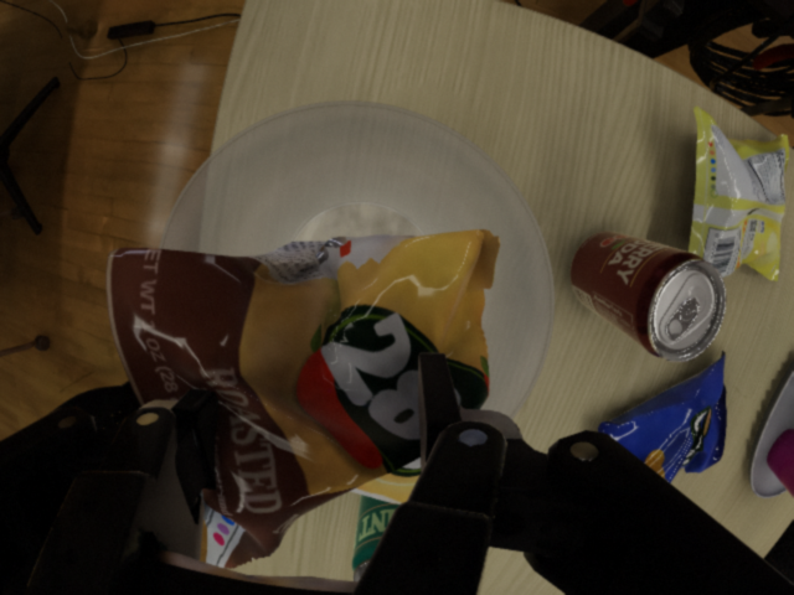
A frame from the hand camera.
**distance camera the red soft drink can @ x=686, y=285
In cm, please.**
16.0 centimetres

**Distance from the jaw tips to the yellow snack bag @ x=723, y=211 along the approach axis in cm?**
10.2 centimetres

**vertical gripper-frame offset to the red soft drink can @ x=686, y=285 in cm?**
1.6 centimetres up

**Is the yellow snack bag @ x=723, y=211 right of the gripper or left of it?**
right

